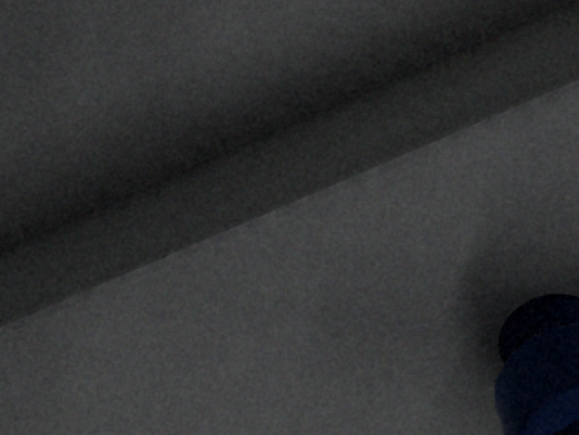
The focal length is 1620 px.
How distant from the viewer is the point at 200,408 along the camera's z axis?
142mm

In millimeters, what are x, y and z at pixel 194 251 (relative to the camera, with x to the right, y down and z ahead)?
(-8, 3, 134)

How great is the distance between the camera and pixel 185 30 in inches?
5.45

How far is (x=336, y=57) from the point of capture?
14.1cm

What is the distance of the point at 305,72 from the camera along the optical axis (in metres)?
0.14

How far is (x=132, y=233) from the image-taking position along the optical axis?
139 mm

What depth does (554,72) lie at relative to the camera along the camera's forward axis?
13.1cm

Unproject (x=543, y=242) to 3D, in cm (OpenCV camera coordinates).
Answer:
(2.1, 0.2, 13.7)

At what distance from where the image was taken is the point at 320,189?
0.13m

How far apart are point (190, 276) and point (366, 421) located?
0.87 inches

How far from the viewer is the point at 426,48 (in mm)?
141

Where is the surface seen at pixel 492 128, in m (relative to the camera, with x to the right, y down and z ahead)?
(0.016, -0.007, 0.130)

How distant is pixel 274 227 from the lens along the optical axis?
0.13 meters

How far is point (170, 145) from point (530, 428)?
1.60 inches
